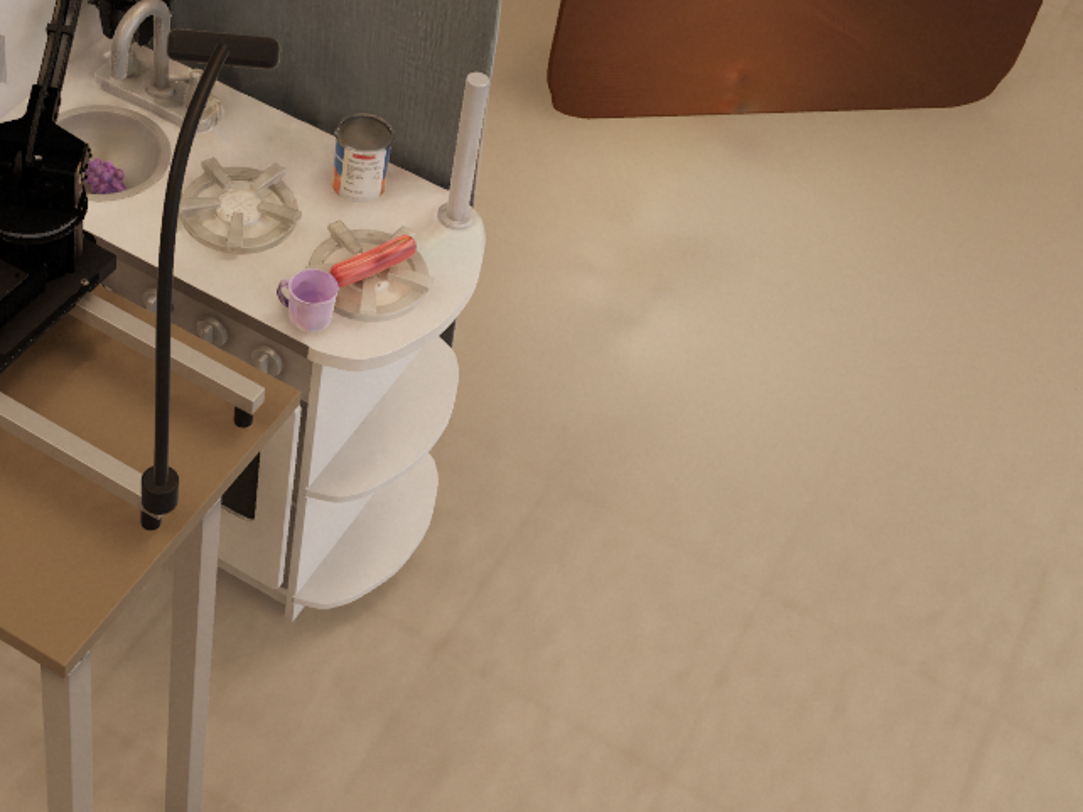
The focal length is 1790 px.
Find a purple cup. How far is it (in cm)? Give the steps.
Position in the image: (321, 294)
Edge pixels: (298, 271), (325, 327)
Apparent span = √((325 - 298)² + (327 - 271)²) = 62 px
Real span ≈ 6.5 cm
Depth = focal length × real span / apparent span = 1790 × 6.5 / 62 = 187.7 cm
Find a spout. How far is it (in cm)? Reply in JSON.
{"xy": [118, 61], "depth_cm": 198.6}
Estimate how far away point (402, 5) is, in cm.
200.0
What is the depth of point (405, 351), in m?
1.886
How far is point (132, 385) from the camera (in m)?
1.667
